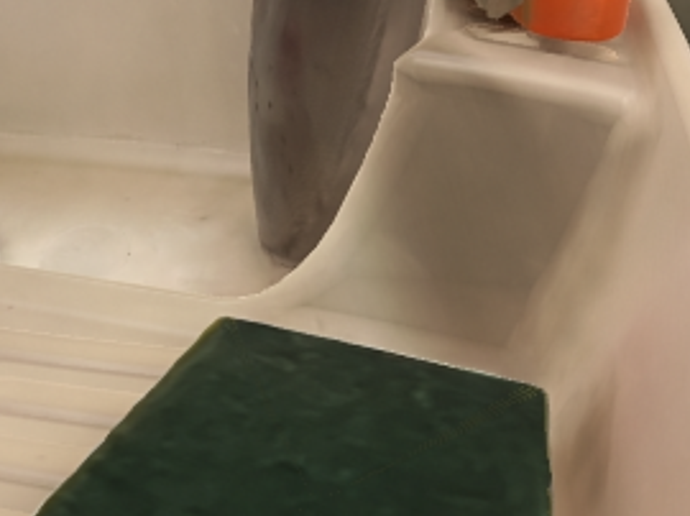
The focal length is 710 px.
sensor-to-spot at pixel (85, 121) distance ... 52 centimetres.
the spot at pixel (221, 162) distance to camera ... 52 centimetres.
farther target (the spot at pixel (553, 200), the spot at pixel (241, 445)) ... The spot at pixel (553, 200).
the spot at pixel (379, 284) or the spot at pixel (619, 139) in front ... The spot at pixel (619, 139).
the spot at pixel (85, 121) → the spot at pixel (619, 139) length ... 46 centimetres.
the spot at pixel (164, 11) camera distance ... 45 centimetres.
